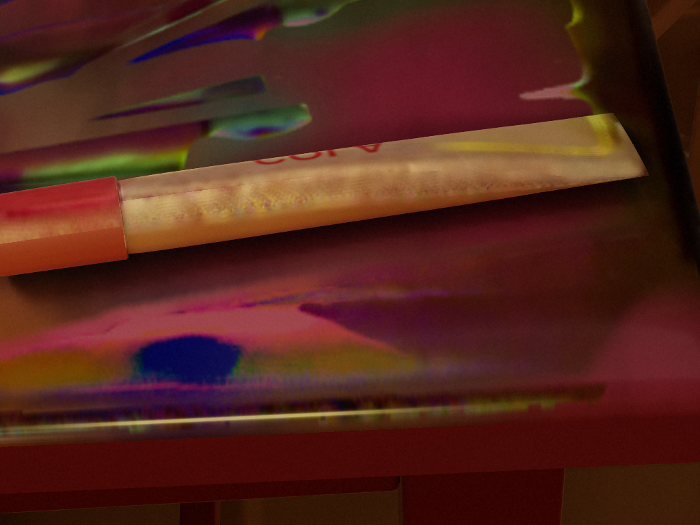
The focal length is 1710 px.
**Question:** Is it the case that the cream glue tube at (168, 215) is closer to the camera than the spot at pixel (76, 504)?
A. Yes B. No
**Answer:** A. Yes

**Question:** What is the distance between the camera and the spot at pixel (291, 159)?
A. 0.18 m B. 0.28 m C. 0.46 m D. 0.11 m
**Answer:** C. 0.46 m

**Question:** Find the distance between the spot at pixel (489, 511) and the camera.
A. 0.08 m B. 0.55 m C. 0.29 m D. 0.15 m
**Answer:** B. 0.55 m

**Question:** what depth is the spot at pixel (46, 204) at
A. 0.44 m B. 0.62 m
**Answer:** A. 0.44 m

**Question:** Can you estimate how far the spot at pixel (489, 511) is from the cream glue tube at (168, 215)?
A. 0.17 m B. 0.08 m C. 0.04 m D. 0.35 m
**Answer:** A. 0.17 m

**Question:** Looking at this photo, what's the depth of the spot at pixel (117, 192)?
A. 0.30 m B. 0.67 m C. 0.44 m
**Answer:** C. 0.44 m

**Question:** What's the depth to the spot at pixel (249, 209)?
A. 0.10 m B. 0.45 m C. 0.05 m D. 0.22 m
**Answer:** B. 0.45 m

